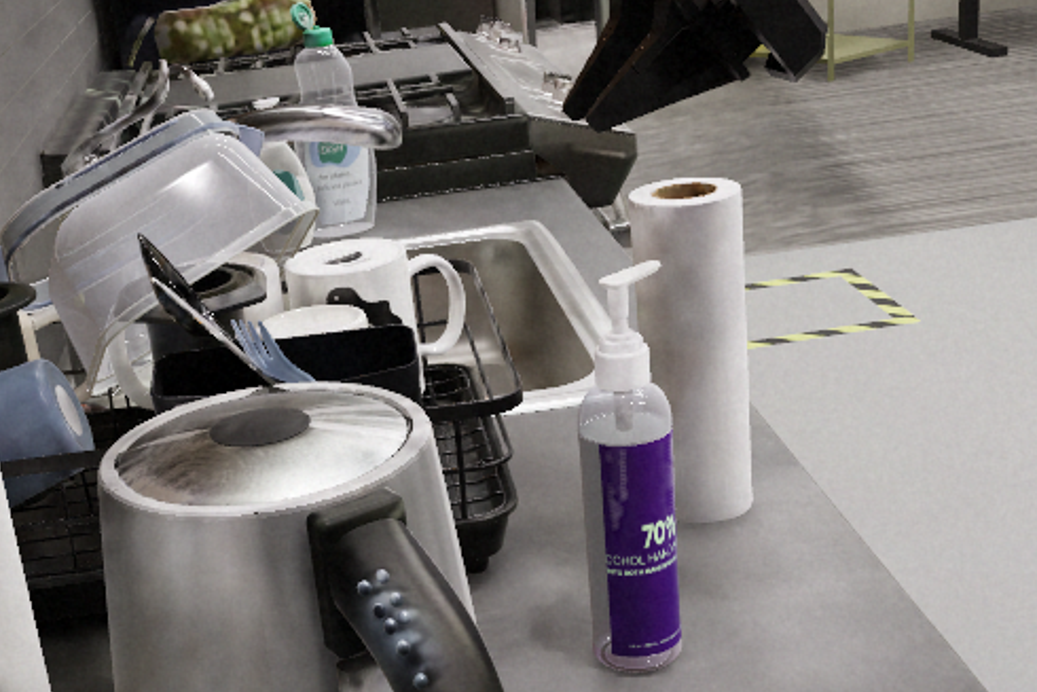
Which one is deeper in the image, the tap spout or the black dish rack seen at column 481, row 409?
the tap spout
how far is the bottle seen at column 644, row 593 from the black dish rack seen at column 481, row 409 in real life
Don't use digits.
one hundred forty-three millimetres
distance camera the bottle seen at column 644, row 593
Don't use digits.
eight hundred eight millimetres
